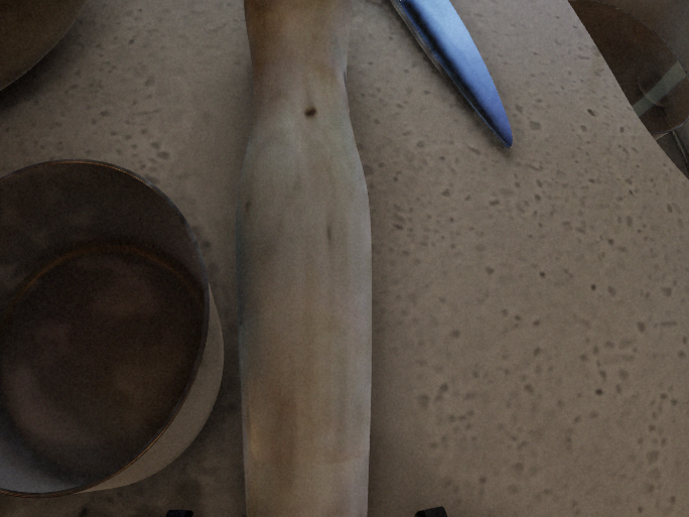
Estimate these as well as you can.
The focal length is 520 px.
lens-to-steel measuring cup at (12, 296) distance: 149 mm.
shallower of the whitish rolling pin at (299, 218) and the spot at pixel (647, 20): The whitish rolling pin at (299, 218).
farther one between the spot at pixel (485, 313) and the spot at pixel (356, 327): The spot at pixel (485, 313).
